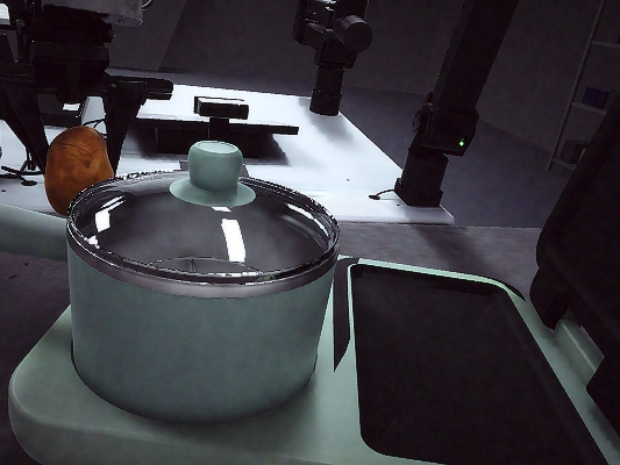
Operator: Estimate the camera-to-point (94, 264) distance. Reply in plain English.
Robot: I'd say 27.2 centimeters.
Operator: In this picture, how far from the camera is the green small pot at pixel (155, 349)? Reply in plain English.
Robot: Close to 27.6 centimeters.
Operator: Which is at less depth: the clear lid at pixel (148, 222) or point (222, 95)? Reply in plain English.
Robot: The clear lid at pixel (148, 222), by the look of it.
